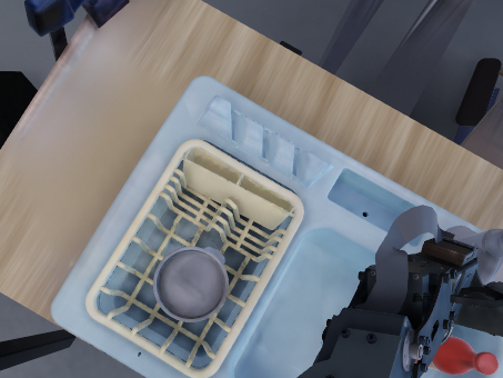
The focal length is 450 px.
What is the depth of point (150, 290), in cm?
45.7
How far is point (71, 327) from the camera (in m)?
0.397
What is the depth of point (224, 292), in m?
0.392
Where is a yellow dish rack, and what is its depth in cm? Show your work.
Pixel: (248, 195)
Edges: (142, 347), (250, 167)
Size in pixels = sqrt((250 - 142)**2 + (347 - 167)**2) = 210 px
True size ~ 18.4 cm
Distance = focal length * true size / size in pixels = 450 * 18.4 / 210 = 39.4 cm
